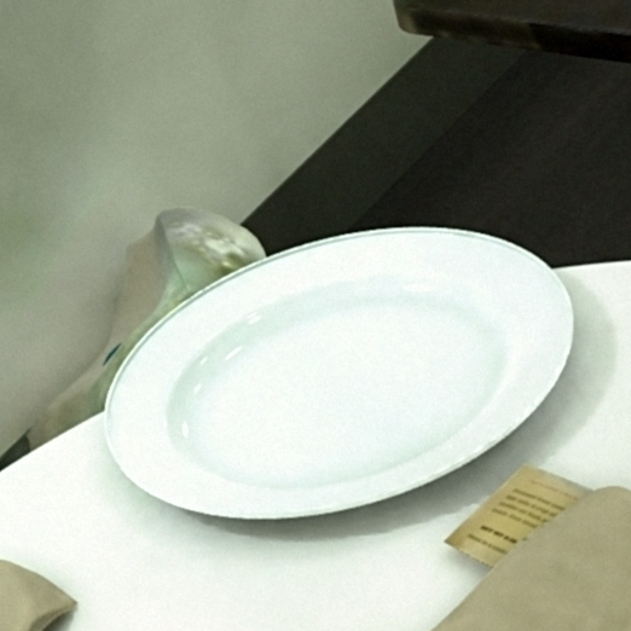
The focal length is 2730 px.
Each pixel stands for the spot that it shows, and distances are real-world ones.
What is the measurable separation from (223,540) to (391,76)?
167.6 cm

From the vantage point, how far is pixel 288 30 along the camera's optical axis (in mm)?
2530

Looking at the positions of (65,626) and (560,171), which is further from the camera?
(560,171)

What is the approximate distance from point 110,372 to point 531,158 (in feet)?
2.522

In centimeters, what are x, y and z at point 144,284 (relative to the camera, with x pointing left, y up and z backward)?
(14.0, 2.5, -224.3)

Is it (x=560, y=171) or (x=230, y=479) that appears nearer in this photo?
(x=230, y=479)

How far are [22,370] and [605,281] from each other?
1248 mm

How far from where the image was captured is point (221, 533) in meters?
1.033

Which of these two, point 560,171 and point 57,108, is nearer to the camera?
point 57,108

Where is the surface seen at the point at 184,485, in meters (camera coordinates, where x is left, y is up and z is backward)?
(0.050, -0.065, -1.044)

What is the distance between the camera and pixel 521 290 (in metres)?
1.100

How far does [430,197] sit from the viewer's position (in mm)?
2656

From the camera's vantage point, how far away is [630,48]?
1.255 metres

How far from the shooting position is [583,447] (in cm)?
102.2

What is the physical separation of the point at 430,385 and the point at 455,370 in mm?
12

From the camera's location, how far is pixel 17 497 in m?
1.088

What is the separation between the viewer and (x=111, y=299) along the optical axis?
93.87 inches
